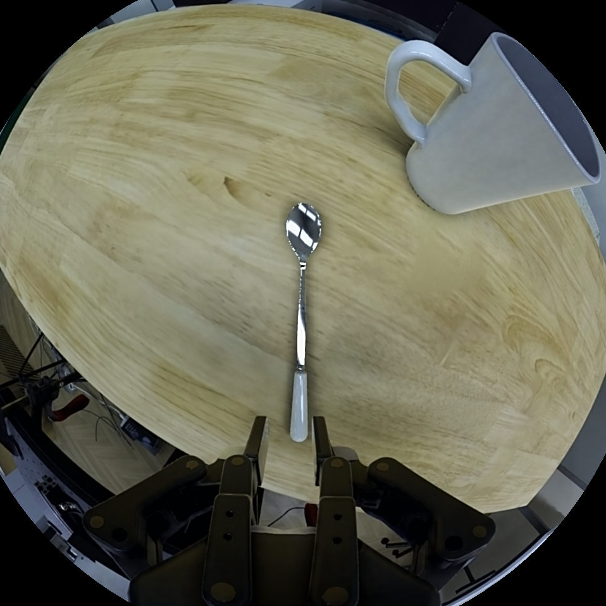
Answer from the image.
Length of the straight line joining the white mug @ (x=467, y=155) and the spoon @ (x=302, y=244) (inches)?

4.7 inches

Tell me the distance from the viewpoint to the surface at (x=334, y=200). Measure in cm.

15.7 centimeters

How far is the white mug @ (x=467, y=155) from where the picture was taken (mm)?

84 millimeters

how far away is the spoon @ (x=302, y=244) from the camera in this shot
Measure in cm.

15.8 centimeters

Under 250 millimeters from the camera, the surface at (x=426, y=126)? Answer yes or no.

yes

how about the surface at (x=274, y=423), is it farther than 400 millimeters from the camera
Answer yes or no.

no

